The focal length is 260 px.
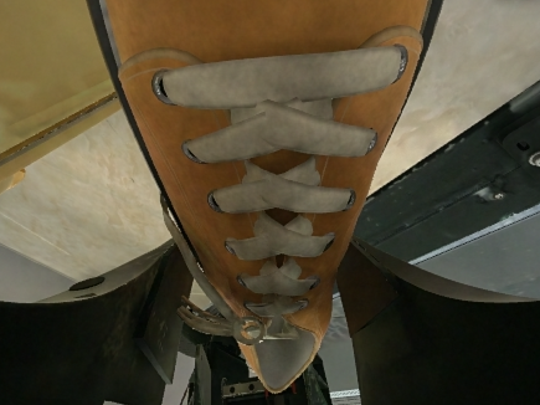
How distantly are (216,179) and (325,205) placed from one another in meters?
0.031

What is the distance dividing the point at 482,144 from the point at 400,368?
241 mm

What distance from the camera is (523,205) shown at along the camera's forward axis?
0.882 feet

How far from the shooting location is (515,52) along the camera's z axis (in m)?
0.188

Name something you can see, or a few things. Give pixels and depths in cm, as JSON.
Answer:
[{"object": "orange shoe", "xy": [240, 44], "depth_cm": 4.8}]

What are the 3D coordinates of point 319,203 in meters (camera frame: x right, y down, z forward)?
(0.013, 0.000, 0.069)

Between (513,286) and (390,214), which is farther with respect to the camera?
(513,286)

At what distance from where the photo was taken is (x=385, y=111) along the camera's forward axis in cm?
6.1

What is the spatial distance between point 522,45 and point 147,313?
0.284 m

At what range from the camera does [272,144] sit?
0.187 feet

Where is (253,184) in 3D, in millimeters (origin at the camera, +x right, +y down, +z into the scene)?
(-4, -5, 65)

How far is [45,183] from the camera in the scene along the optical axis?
1.294 feet

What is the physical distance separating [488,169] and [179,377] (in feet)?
2.663

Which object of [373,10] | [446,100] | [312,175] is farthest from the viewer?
[446,100]

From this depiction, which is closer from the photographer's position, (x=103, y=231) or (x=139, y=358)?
(x=139, y=358)

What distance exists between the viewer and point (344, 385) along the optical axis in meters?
0.731

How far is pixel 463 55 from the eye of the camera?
194mm

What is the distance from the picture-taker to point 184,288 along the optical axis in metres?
0.121
